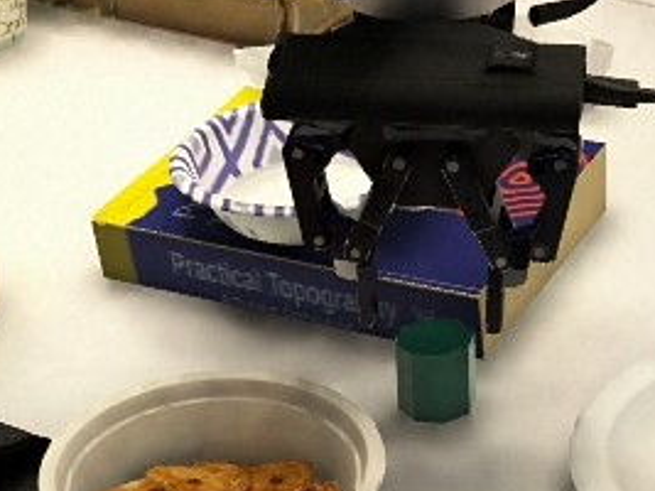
I need to know: is the green block at pixel (x=428, y=354) nearer the camera than point (x=20, y=290) is? (Y/N)
Y
I need to know: is point (x=528, y=150) nearer the camera than point (x=35, y=219) is? (Y/N)
Y
I need to know: is point (x=587, y=99) nearer the camera than point (x=1, y=133) is? (Y/N)
Y
I need to know: is point (x=244, y=303) nearer the camera than point (x=165, y=465) is? (Y/N)
N
Please compute the straight-line distance between the green block at pixel (x=428, y=354) and point (x=1, y=133).
approx. 46.9 centimetres
